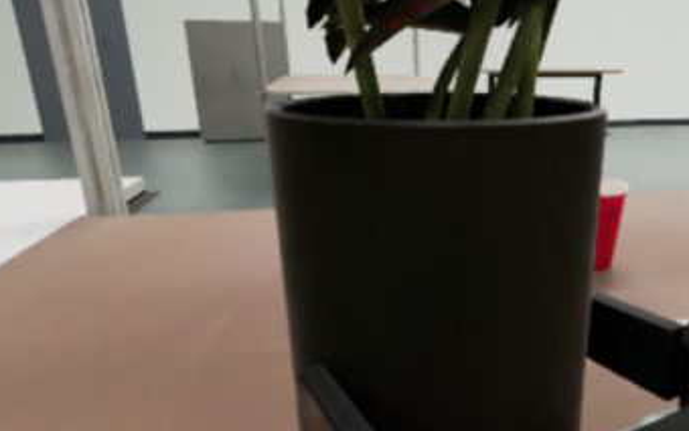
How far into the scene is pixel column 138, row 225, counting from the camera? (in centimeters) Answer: 82.5 cm
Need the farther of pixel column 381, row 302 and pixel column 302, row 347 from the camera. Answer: pixel column 302, row 347
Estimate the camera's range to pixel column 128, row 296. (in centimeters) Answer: 58.9 cm
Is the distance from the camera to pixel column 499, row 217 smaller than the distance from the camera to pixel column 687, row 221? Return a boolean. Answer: true
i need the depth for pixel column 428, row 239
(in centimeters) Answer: 12.1 cm
